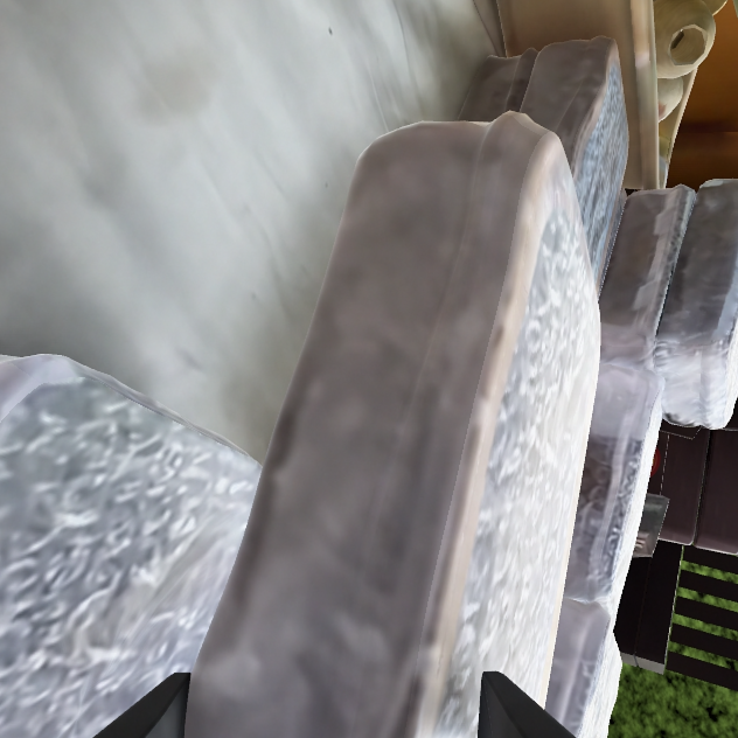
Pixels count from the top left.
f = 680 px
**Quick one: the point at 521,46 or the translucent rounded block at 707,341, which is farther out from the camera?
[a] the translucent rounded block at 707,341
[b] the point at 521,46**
[b]

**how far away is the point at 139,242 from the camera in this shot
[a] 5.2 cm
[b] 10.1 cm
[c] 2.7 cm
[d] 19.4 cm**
[d]

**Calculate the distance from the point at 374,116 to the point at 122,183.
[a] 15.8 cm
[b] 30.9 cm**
[a]

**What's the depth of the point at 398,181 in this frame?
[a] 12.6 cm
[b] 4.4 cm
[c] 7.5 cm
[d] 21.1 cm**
[a]

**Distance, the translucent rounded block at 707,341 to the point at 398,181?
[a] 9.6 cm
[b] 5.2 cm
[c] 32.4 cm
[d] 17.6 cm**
[c]

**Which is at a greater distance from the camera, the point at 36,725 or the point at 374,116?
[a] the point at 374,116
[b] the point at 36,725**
[a]

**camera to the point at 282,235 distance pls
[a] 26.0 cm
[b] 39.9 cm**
[a]

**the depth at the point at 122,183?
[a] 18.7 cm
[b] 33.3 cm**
[a]

